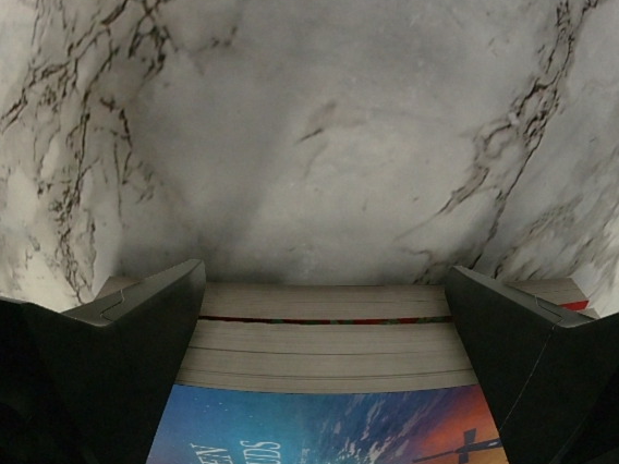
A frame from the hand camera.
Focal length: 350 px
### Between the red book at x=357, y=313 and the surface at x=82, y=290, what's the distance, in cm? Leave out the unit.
11.6

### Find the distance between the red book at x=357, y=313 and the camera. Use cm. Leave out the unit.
11.1

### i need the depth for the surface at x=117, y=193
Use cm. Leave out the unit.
10.2

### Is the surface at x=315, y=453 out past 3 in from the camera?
Yep

